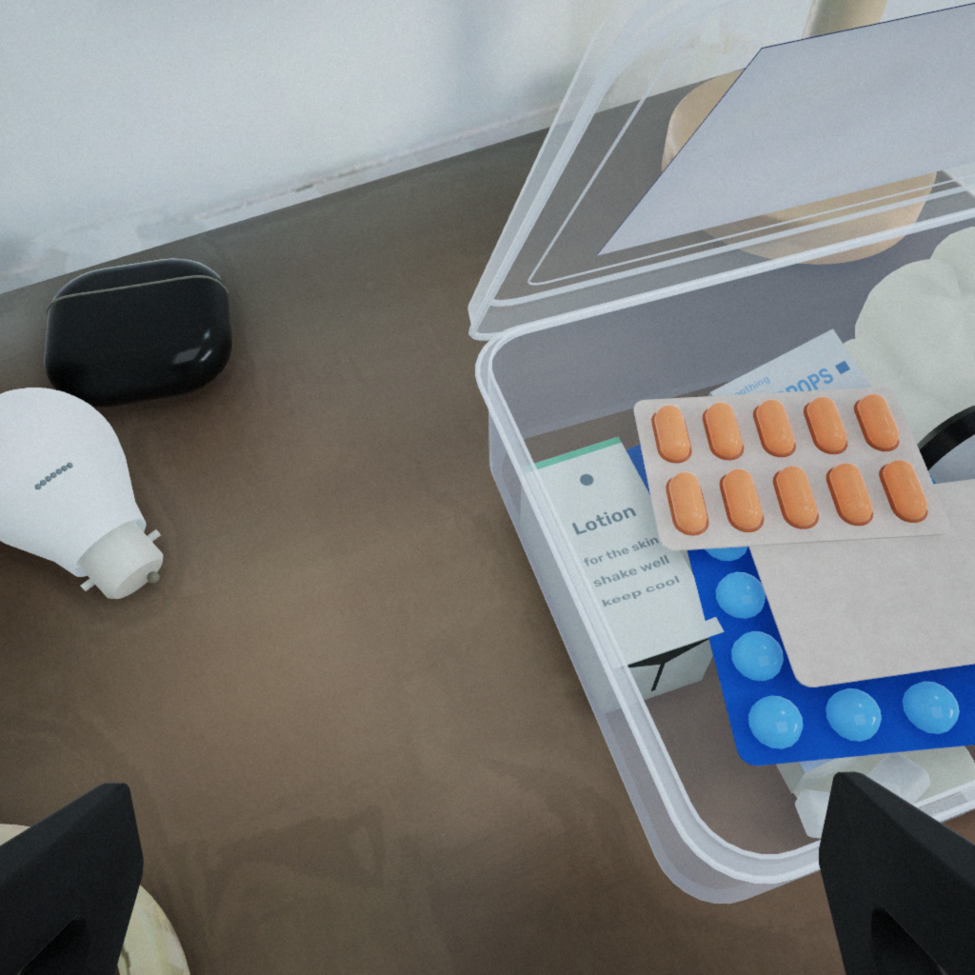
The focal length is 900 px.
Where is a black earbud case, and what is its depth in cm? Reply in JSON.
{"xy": [173, 302], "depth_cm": 30.0}
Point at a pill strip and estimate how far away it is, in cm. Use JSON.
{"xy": [875, 596], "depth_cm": 21.2}
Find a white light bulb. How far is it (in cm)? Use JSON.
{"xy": [45, 431], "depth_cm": 24.0}
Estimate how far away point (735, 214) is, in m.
0.23
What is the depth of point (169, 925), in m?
0.21
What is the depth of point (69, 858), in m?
0.09
